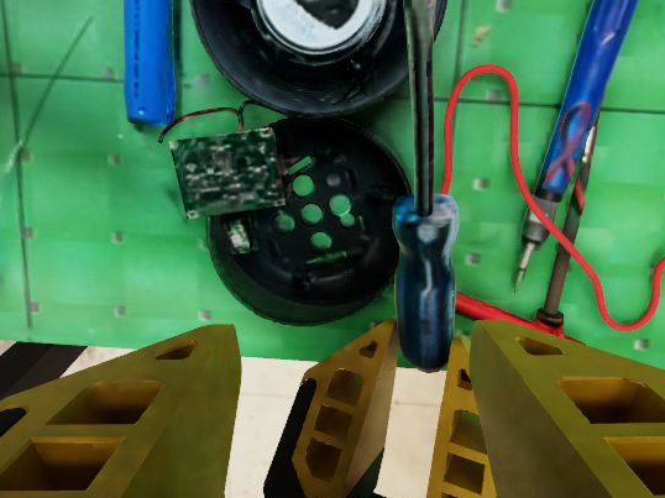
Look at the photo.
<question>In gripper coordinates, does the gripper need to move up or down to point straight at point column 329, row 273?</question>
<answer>down</answer>
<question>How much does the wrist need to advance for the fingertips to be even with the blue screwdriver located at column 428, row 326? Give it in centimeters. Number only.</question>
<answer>5.1</answer>
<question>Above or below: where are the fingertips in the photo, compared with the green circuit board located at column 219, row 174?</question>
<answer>below</answer>
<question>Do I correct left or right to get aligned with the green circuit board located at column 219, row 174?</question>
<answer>left</answer>
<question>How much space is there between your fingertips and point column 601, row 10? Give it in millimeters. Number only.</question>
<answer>193</answer>
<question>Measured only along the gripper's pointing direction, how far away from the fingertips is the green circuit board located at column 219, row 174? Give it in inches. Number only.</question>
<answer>5.0</answer>
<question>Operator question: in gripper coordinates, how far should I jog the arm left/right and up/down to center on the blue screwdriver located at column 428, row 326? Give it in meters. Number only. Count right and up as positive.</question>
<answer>(+0.028, -0.048)</answer>
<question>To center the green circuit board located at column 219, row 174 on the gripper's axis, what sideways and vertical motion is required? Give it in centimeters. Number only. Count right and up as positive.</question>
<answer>(-5.5, -3.5)</answer>
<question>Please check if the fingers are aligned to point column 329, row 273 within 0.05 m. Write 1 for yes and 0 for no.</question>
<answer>0</answer>
